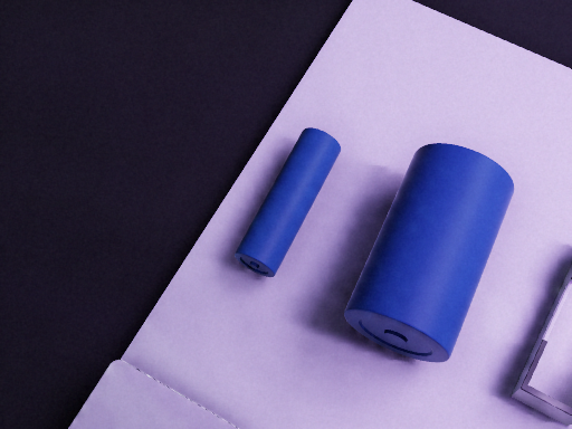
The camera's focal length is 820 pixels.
Depth comparison of the spot at x=238, y=69 and the large blue cylinder located at x=445, y=274: the farther is the spot at x=238, y=69.
Depth comparison of the spot at x=427, y=382 and the spot at x=22, y=134: the farther is the spot at x=22, y=134.
Depth comparison of the spot at x=420, y=154 and the spot at x=560, y=75: the farther is the spot at x=560, y=75.
Measured from the camera, the thin blue rod located at x=295, y=177 is 260 millimeters away.
From where the picture was taken, the spot at x=129, y=305 is about 267 millimeters away.
The distance between the lens and the spot at x=213, y=85 is 299 millimeters.
The segment joining the thin blue rod located at x=295, y=177 and the large blue cylinder located at x=445, y=274 has a length of 60 millimeters.
